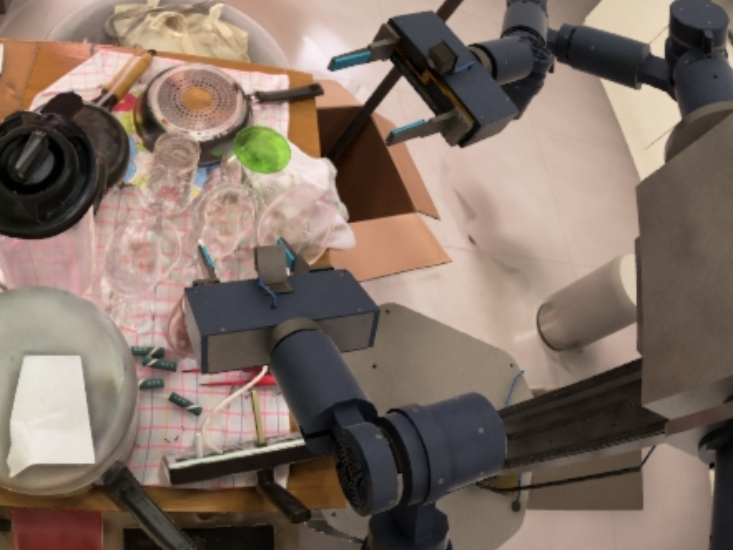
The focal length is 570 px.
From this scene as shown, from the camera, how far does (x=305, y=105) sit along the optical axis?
100.9cm

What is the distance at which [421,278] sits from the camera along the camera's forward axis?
6.221ft

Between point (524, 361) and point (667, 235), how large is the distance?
1.42 m

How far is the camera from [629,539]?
6.083 ft

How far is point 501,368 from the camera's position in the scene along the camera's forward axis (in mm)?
1383

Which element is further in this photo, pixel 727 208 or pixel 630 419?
pixel 630 419

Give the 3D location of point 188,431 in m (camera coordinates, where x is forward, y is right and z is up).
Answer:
(0.700, -0.231, -0.206)

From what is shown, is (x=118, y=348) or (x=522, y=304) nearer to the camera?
(x=118, y=348)

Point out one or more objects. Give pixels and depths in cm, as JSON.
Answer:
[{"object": "black blender lid", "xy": [29, 176], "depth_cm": 47.3}, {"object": "white paper sheet", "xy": [59, 417], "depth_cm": 47.9}]

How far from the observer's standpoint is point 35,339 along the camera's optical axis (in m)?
0.51

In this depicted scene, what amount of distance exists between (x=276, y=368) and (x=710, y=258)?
0.44 metres

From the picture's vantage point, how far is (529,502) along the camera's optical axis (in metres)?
1.73

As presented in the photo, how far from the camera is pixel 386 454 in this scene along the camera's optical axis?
0.35 metres

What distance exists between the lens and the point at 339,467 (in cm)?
37.9

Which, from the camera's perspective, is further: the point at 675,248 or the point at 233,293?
the point at 675,248

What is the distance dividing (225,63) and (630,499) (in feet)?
6.60

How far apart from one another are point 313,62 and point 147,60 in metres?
1.33

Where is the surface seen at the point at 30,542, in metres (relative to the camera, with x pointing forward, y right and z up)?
(0.723, -0.525, -0.430)
